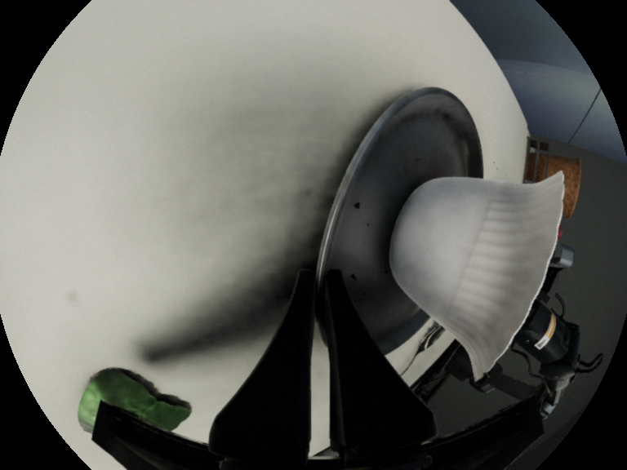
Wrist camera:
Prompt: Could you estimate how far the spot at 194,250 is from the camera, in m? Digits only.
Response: 0.071

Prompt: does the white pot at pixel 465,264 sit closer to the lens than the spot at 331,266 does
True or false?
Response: true

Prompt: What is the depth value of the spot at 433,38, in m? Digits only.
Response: 0.097

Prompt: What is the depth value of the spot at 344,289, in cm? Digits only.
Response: 8.0

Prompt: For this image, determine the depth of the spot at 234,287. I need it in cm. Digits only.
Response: 8.5

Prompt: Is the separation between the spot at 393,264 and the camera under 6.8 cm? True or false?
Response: false

